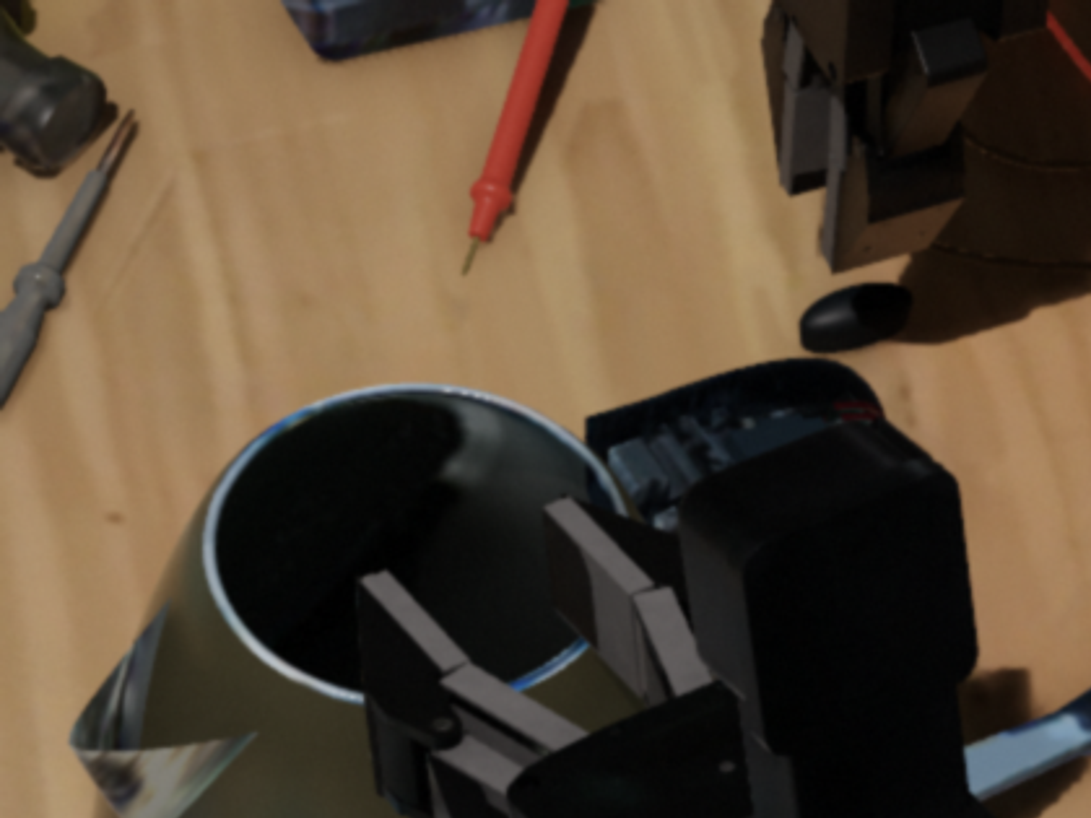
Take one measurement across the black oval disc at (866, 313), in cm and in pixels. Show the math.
Real size ≈ 3.0 cm
Edges: (800, 330), (914, 302)
Size in pixels = √((914 − 800)² + (330 − 302)²) = 117 px
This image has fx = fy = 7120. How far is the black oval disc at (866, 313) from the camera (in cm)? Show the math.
Distance = focal length × real size ÷ size in pixels = 7120 × 3.0 ÷ 117 = 182.6 cm
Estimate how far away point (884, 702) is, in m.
1.302
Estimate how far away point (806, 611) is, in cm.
128.3
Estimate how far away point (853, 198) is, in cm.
173.2
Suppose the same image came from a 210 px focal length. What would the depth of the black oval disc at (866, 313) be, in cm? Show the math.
Distance = focal length × real size ÷ size in pixels = 210 × 3.0 ÷ 117 = 5.4 cm
